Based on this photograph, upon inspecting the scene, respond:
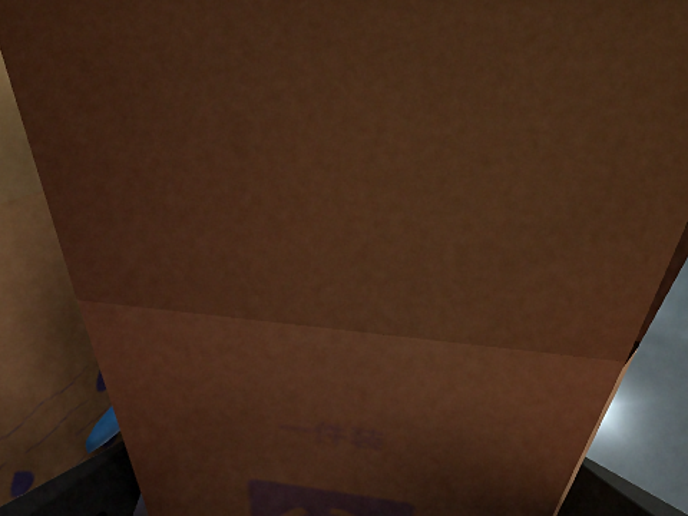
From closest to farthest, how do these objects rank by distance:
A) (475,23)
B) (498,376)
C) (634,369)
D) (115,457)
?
(475,23), (498,376), (115,457), (634,369)

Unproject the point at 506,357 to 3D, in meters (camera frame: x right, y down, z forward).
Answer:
(0.024, 0.015, 0.060)

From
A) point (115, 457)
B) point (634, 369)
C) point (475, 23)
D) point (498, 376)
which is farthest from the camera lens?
point (634, 369)

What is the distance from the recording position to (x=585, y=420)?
64mm

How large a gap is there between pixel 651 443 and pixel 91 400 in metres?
0.210

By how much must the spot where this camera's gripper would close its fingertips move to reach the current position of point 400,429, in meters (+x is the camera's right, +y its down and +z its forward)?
(0.009, -0.021, -0.029)

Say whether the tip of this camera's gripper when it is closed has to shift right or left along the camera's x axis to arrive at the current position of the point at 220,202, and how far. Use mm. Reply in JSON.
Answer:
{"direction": "left", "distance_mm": 17}

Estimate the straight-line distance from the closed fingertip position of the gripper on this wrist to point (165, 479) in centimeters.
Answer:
4.1

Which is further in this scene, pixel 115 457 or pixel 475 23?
pixel 115 457

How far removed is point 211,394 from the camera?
7.3 cm

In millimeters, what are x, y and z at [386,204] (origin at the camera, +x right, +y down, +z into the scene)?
(5, -7, 52)

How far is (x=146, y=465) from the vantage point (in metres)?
0.086

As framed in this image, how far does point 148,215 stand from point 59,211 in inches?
0.54

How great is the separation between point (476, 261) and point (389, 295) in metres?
0.013

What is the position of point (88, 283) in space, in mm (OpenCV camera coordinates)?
(-40, 4, 65)

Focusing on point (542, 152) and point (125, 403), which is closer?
point (542, 152)

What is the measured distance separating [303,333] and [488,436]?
0.036 metres

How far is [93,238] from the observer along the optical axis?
0.060m

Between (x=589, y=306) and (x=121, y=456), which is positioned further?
(x=121, y=456)

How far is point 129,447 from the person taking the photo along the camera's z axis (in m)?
0.084

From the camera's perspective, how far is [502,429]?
0.221 feet

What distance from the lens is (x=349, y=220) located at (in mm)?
53

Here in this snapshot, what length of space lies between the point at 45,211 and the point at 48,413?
58mm

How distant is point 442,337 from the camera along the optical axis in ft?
0.198

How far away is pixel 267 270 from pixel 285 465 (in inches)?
1.72

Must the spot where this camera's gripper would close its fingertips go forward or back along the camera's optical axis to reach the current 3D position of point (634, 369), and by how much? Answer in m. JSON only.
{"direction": "forward", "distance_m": 0.103}

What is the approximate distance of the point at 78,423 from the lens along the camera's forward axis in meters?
0.127
